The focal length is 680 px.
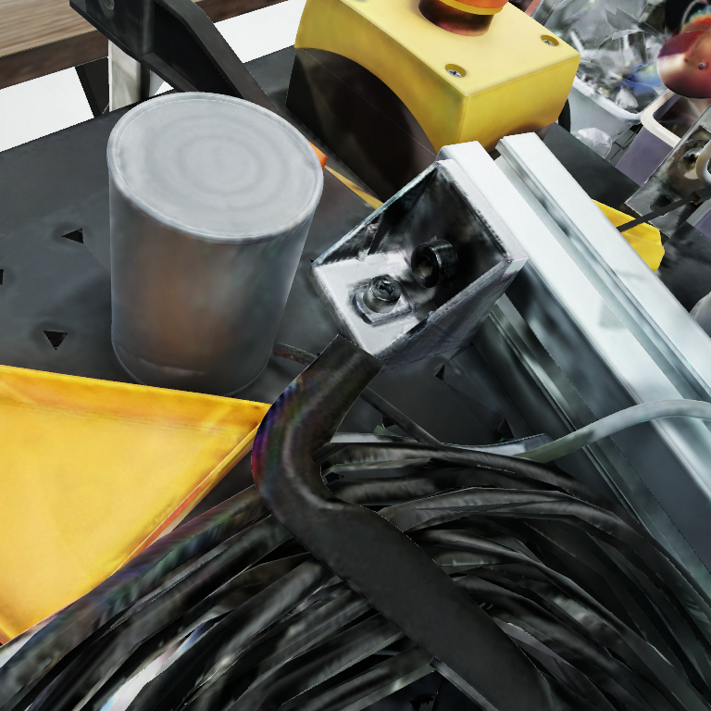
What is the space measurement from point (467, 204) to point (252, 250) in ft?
0.25

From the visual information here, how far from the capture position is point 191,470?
0.16m

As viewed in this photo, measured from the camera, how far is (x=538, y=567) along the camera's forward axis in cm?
13.5

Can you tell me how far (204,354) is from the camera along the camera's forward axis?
0.16m

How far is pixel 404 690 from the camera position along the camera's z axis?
0.15m

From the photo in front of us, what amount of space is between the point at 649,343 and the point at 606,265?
0.98 inches

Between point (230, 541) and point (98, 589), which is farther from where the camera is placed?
point (230, 541)

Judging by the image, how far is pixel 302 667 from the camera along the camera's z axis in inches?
4.54

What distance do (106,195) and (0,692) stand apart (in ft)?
0.48

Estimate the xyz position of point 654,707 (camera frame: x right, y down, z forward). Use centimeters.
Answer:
(5.7, 6.7, 13.1)

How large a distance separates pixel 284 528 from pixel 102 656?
3.6 cm

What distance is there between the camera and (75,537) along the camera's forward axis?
0.15m

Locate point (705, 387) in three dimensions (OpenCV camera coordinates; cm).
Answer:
(9.0, 0.8, 17.6)

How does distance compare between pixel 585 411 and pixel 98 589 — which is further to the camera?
pixel 585 411

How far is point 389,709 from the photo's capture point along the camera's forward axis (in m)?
0.15

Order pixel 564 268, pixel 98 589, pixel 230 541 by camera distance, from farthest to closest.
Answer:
1. pixel 564 268
2. pixel 230 541
3. pixel 98 589

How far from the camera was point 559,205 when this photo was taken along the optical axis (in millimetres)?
202
